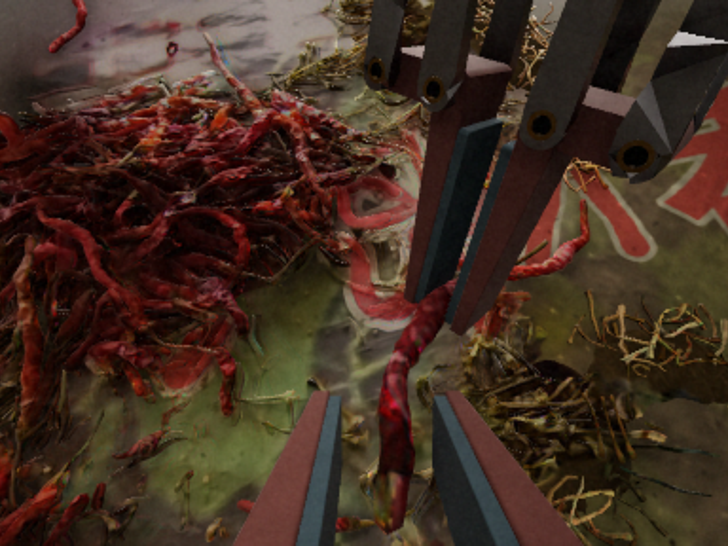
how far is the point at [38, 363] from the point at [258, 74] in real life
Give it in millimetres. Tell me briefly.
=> The point at [258, 74] and the point at [38, 363] are 298 mm apart.
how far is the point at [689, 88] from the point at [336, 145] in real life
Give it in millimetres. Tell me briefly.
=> The point at [336, 145] and the point at [689, 88] are 283 mm apart.
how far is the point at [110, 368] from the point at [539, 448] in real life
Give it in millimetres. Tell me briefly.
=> The point at [539, 448] and the point at [110, 368] are 276 mm apart.
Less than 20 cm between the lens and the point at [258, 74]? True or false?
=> False.
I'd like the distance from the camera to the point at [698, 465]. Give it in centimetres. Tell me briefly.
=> Along the camera's viewing axis, the point at [698, 465] is 24 cm out.
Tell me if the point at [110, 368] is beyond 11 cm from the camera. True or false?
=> True.
